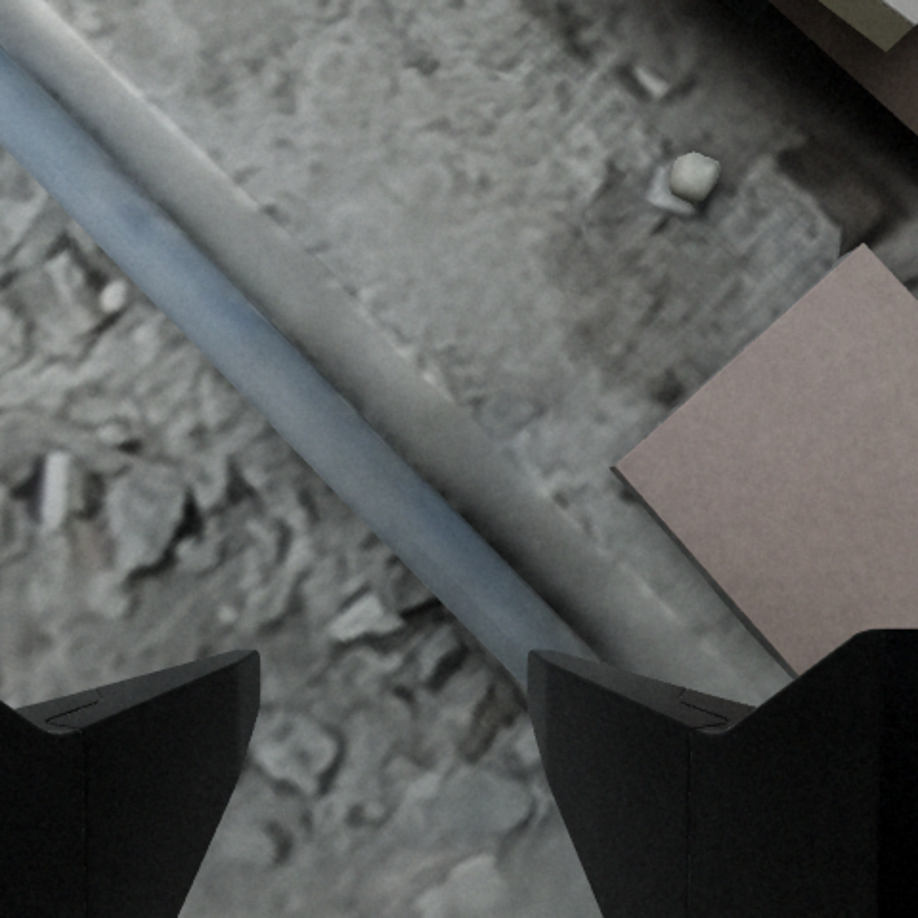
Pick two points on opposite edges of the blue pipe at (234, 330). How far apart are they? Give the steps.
True size ≈ 1.9 cm
Edges: (206, 358), (258, 308)
Size in pixels = sqrt((258 - 206)^2 + (358 - 308)^2) = 72 px
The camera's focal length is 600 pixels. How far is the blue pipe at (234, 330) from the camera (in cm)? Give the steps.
Depth = focal length * true size / size in pixels = 600 * 1.9 / 72 = 15.8 cm
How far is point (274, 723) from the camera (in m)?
0.163
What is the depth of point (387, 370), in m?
0.161
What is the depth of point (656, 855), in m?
0.062
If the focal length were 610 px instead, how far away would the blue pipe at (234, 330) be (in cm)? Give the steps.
Depth = focal length * true size / size in pixels = 610 * 1.9 / 72 = 16.1 cm
